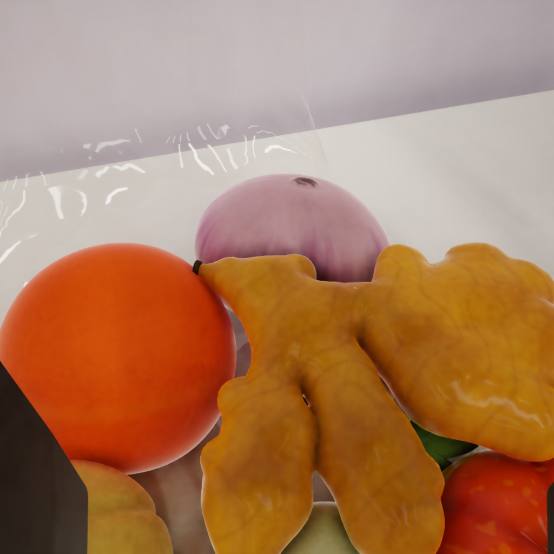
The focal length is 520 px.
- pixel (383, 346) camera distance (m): 0.150
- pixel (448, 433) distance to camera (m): 0.141
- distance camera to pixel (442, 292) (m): 0.156
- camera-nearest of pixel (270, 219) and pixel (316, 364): pixel (316, 364)
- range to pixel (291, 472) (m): 0.122
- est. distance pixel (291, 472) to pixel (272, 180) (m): 0.115
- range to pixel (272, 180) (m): 0.202
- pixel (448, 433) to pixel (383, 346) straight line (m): 0.029
